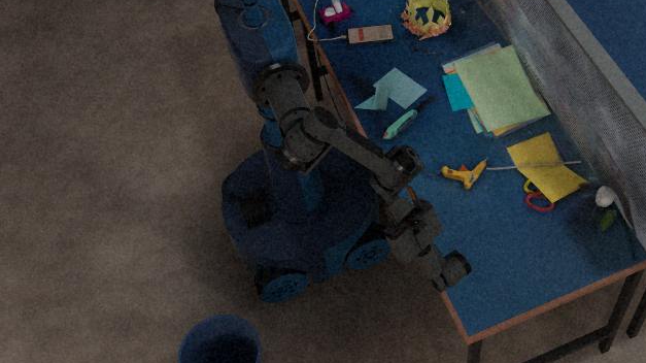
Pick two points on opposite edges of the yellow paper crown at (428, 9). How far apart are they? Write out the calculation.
Actual span ≈ 17.4 cm
Edge pixels: (400, 16), (449, 4)
Apparent span = √((449 − 400)² + (16 − 4)²) = 50 px
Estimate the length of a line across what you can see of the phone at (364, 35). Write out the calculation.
Actual span ≈ 16.3 cm
Edge pixels: (346, 37), (393, 32)
Apparent span = √((393 − 346)² + (37 − 32)²) = 47 px
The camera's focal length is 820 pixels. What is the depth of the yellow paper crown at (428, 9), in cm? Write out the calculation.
Distance from the camera = focal length × actual span / apparent span = 820 × 17.4 / 50 = 285.4 cm
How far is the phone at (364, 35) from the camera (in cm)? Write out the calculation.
Distance from the camera = focal length × actual span / apparent span = 820 × 16.3 / 47 = 284.4 cm
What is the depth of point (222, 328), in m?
2.80
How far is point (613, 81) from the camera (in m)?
2.19
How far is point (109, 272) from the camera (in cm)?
318.4
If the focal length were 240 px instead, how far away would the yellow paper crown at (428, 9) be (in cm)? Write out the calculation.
Distance from the camera = focal length × actual span / apparent span = 240 × 17.4 / 50 = 83.5 cm
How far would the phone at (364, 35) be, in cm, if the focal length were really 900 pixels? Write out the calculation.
Distance from the camera = focal length × actual span / apparent span = 900 × 16.3 / 47 = 312.1 cm
